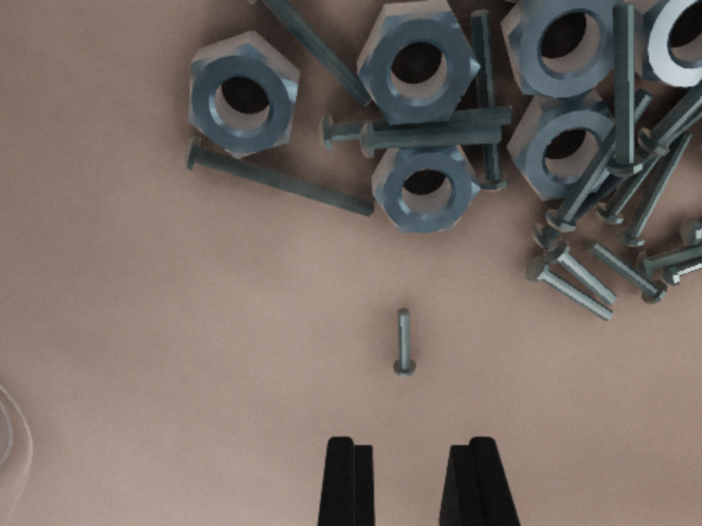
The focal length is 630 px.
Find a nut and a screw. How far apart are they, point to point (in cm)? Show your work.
Nut: pixel (531, 67), depth ≈ 10.4 cm
Screw: pixel (443, 137), depth ≈ 11.3 cm
Difference in the image plane ≈ 1.6 cm
Depth difference = 11.3 − 10.4 = 0.9 cm
Distance = √(difference in the image plane² + depth difference²) = √(1.6² + 0.9²) = 1.8 cm
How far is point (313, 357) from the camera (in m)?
0.161
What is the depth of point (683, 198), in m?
0.132
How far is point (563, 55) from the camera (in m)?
0.113
